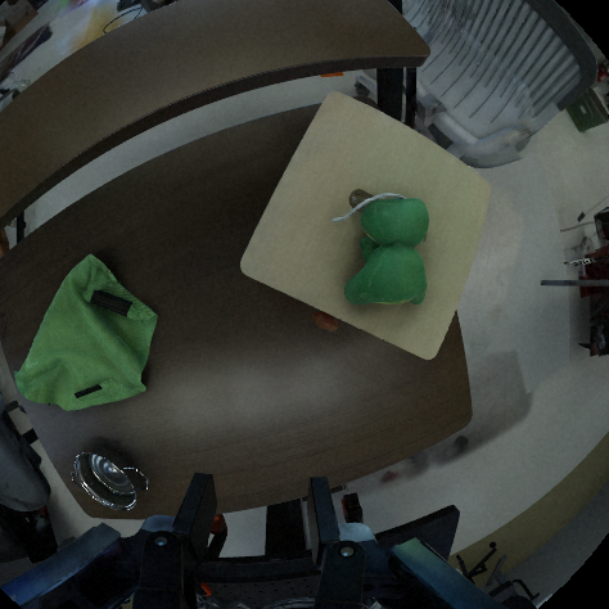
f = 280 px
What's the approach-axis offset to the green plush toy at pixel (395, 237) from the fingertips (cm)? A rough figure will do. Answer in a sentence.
Counting only the direction the gripper points, the green plush toy at pixel (395, 237) is ahead of the jaw tips by 4 centimetres.

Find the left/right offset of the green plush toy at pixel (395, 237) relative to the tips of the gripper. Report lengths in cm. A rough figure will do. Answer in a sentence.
The left/right gap between the gripper fingers and the green plush toy at pixel (395, 237) measures 7 centimetres to the right.

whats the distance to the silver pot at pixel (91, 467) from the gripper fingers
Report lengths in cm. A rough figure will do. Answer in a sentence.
The gap between the jaw tips and the silver pot at pixel (91, 467) is about 36 centimetres.

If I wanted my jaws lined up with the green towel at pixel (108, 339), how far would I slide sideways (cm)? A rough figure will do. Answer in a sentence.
Seen from the wrist camera, the green towel is offset from the fingertips by 17 centimetres to the left.

